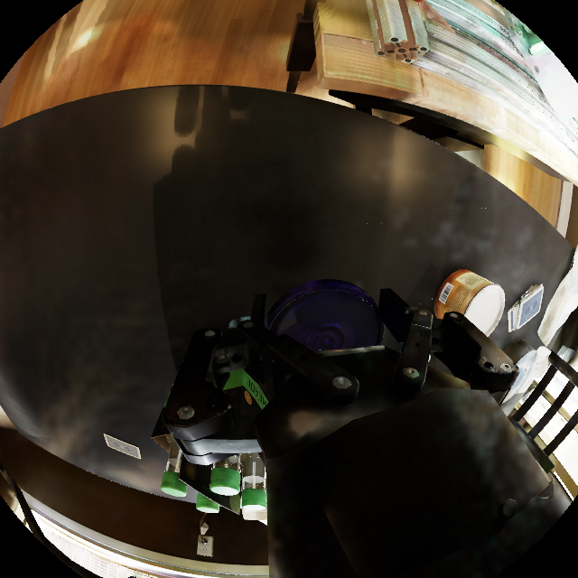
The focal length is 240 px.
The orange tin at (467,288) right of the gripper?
yes
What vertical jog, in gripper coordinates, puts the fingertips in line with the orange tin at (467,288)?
down by 19 millimetres
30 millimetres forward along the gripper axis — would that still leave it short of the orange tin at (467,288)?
yes
